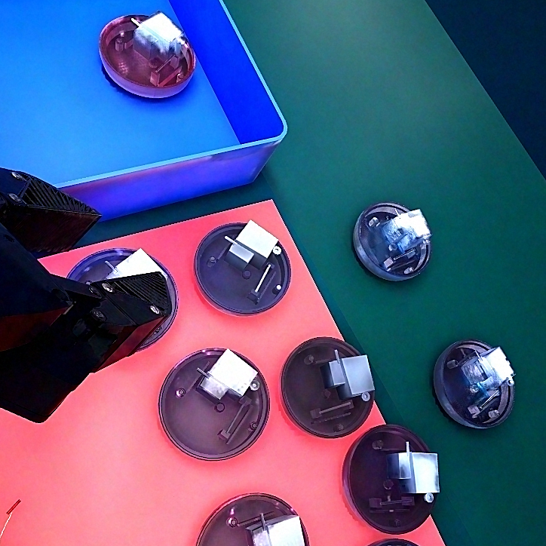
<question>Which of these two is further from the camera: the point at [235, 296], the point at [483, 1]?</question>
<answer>the point at [483, 1]</answer>
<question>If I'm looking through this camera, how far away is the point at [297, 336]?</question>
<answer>343 millimetres</answer>
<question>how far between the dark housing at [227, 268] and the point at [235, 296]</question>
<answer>20 millimetres</answer>
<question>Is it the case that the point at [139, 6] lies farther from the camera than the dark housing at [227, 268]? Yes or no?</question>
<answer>yes</answer>
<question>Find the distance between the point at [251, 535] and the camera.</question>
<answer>272 millimetres</answer>
